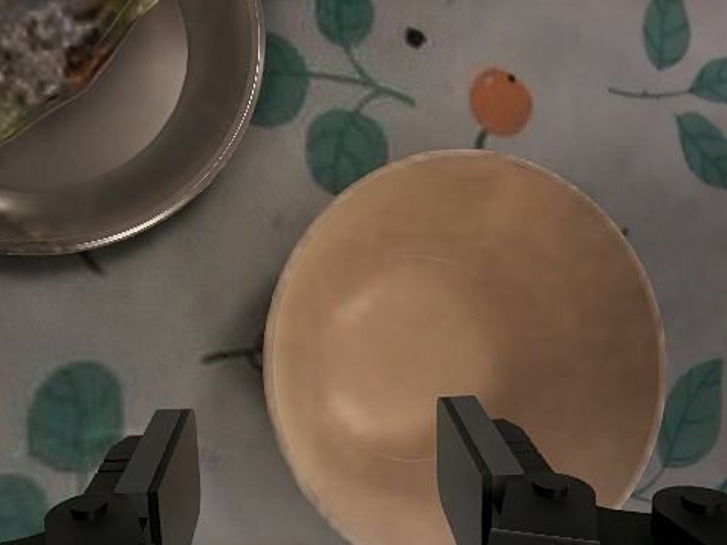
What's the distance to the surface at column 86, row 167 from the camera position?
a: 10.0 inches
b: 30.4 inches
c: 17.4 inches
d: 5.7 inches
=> a
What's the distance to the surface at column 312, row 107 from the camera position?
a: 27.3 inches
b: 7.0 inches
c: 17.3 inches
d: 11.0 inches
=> d
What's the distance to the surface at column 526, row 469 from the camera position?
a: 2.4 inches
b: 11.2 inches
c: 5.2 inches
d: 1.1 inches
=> c
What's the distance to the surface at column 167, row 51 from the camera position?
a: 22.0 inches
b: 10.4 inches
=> b
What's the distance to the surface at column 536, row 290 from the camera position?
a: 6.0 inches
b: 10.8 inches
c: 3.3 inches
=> b
